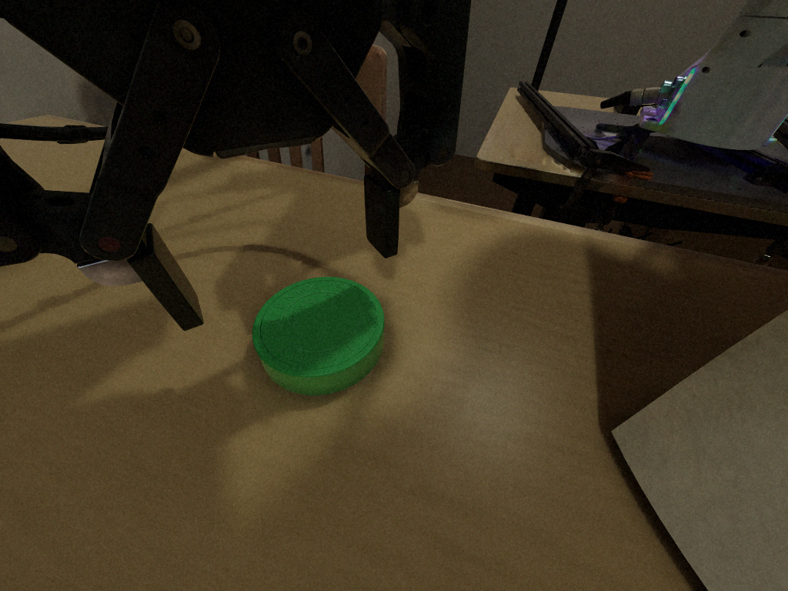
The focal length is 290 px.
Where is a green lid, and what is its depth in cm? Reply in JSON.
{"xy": [305, 328], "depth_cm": 15.2}
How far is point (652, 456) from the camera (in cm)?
11.4
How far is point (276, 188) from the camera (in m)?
0.302
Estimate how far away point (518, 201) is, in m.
1.245
